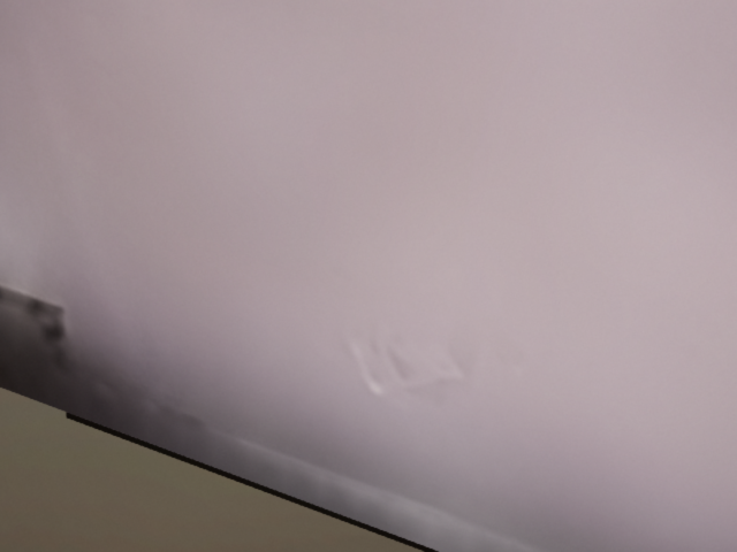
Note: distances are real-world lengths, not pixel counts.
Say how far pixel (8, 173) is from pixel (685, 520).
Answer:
about 16.2 inches
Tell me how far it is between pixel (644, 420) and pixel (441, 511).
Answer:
about 5.7 inches
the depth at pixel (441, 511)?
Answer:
about 34.2 inches
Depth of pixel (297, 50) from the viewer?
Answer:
about 29.5 inches
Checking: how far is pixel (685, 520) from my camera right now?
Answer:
about 31.6 inches
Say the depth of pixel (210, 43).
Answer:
about 30.2 inches
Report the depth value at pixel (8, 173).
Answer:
about 34.1 inches
